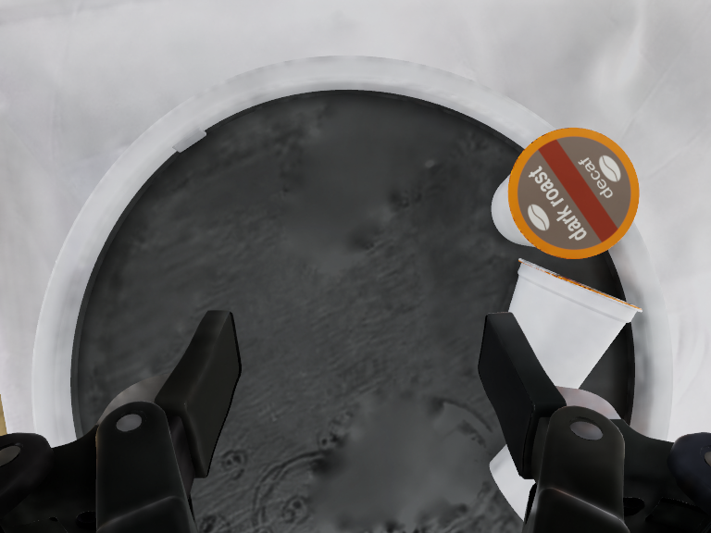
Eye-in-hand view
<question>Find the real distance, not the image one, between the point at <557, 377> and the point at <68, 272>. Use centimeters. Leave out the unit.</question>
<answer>21.8</answer>
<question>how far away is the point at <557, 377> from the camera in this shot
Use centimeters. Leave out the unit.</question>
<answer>16.6</answer>
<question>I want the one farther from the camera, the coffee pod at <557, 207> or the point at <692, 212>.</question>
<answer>point at <692, 212></answer>
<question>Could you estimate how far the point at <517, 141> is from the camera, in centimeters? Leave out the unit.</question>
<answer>19.8</answer>
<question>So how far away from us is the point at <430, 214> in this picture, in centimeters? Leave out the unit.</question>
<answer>20.2</answer>
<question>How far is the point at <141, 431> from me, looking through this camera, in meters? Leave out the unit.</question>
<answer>0.073</answer>
